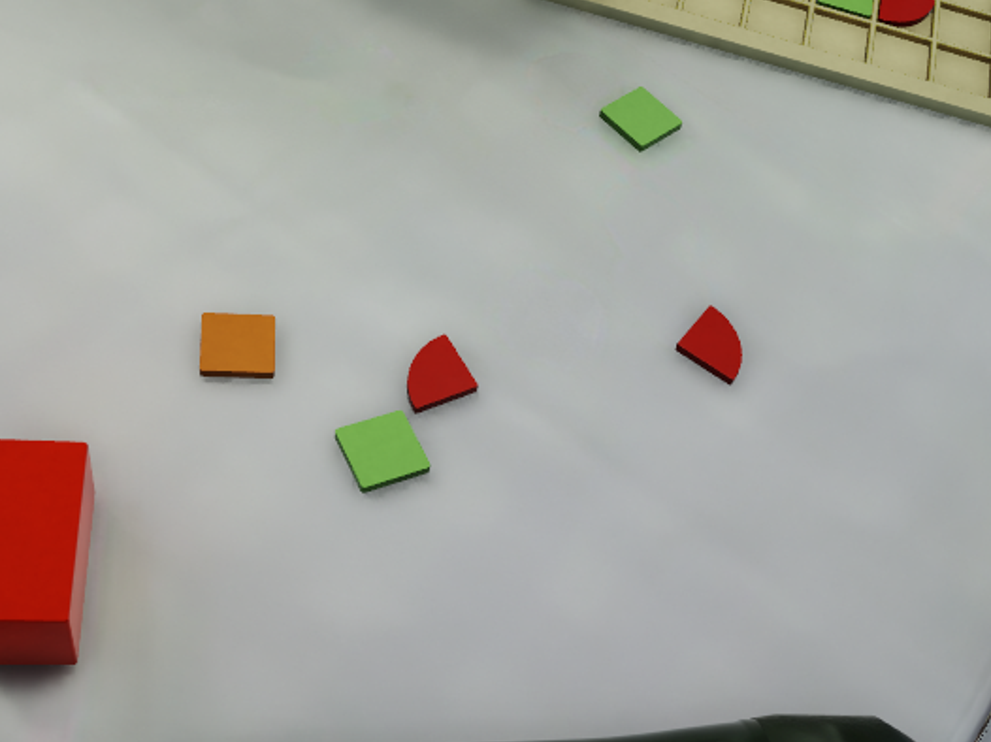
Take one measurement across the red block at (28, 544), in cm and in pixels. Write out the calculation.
Physical span ≈ 6.7 cm
Edges: (16, 664), (40, 440)
Apparent span = sqrt((40 - 16)^2 + (664 - 440)^2) = 225 px
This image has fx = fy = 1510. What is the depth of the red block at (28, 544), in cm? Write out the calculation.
Depth = focal length * physical span / apparent span = 1510 * 6.7 / 225 = 45.0 cm
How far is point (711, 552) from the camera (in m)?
0.51
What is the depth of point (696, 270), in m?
0.58
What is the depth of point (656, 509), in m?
0.52
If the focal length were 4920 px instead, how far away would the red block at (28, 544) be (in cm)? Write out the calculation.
Depth = focal length * physical span / apparent span = 4920 * 6.7 / 225 = 146.5 cm
